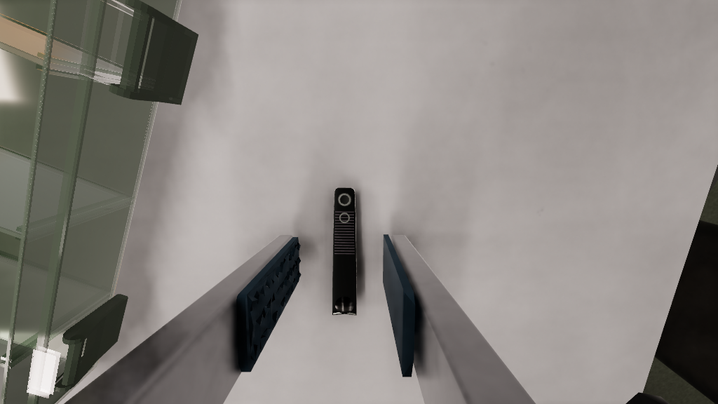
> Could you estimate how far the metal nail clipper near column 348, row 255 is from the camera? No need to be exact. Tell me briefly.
12 centimetres.
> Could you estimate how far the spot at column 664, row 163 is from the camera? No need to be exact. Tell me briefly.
12 centimetres.
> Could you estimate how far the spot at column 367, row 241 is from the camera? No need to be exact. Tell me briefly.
12 centimetres.
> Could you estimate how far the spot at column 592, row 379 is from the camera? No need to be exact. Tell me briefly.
14 centimetres.
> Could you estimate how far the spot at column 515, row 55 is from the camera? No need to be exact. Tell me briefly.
10 centimetres.
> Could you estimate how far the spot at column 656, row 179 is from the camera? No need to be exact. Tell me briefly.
12 centimetres.
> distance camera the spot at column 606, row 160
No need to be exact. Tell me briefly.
12 centimetres.
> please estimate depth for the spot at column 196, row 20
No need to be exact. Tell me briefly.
Close to 10 centimetres.
